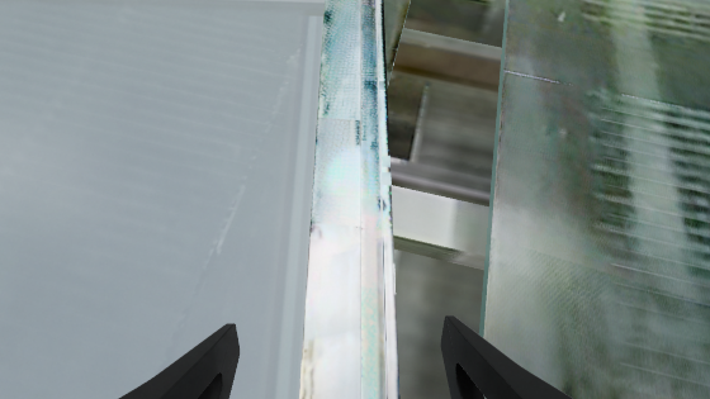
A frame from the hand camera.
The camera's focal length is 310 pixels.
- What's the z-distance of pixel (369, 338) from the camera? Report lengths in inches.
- 5 inches
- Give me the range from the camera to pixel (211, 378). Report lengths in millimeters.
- 86 millimeters
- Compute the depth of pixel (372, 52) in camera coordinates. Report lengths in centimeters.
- 20 centimeters
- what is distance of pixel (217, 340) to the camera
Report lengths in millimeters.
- 91 millimeters
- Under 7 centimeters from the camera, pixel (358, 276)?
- no
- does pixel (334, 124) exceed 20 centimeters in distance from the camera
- no
